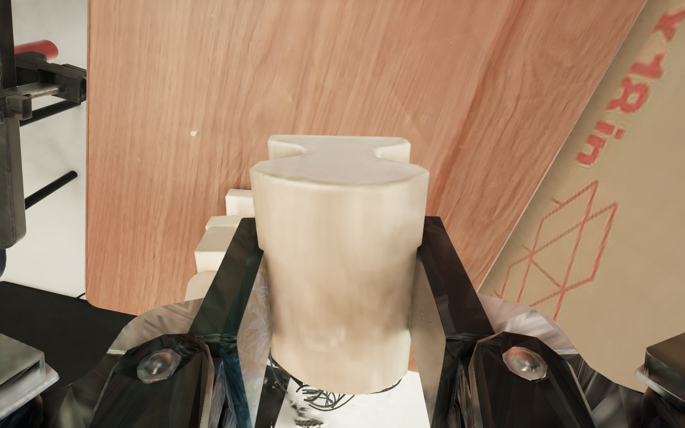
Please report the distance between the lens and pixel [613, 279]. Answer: About 267 millimetres.
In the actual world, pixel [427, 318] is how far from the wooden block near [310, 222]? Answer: About 26 millimetres.
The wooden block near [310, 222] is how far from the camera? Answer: About 65 millimetres.
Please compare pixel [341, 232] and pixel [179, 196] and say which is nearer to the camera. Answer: Pixel [341, 232].
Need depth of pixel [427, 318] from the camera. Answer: About 67 millimetres.
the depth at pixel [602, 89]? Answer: About 292 millimetres.
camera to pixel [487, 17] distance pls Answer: About 251 millimetres.
